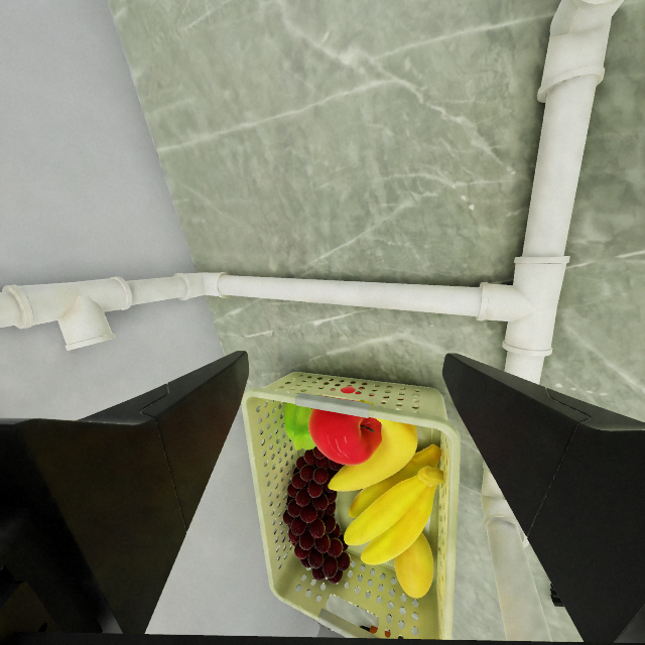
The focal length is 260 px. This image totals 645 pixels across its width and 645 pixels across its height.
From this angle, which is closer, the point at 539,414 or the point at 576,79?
the point at 539,414

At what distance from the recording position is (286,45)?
0.858 feet

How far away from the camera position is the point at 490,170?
219mm

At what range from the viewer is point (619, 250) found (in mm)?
199

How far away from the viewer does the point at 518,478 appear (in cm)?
7.1

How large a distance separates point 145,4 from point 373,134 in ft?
1.099

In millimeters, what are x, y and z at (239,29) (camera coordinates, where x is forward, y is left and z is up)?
(277, 87, 306)

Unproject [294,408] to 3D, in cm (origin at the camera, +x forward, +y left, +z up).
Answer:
(31.7, 3.3, -10.3)

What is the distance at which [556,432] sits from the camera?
6.0 cm

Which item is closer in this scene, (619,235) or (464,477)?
(619,235)

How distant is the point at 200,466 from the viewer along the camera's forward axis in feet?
0.242

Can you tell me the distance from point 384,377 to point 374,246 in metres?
0.144

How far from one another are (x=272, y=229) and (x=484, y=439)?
0.971 feet

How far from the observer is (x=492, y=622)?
12.40 inches

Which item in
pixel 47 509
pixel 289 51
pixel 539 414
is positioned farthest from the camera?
pixel 289 51

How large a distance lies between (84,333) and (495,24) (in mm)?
404

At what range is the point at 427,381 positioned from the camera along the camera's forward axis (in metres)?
0.280

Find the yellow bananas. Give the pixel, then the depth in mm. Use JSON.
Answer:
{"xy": [380, 519], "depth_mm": 273}
